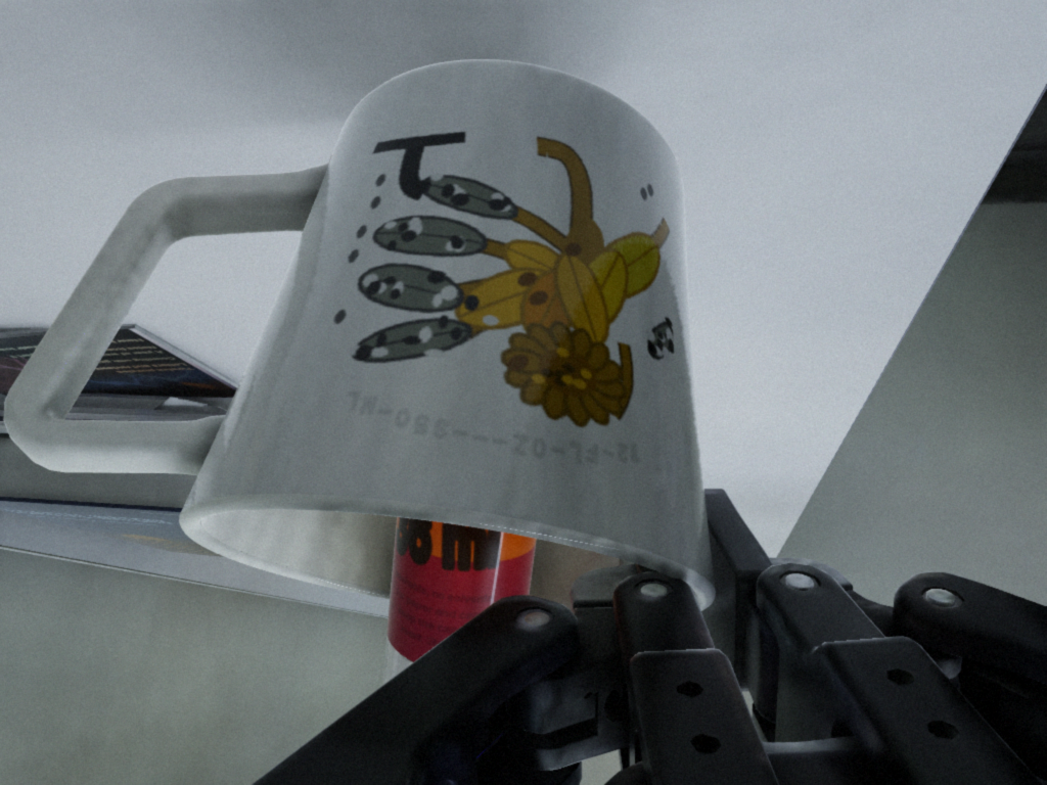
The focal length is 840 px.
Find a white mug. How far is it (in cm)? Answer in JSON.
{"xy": [538, 347], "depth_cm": 12.4}
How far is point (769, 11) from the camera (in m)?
0.193
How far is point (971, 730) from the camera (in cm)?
8.6
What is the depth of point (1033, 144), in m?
1.584
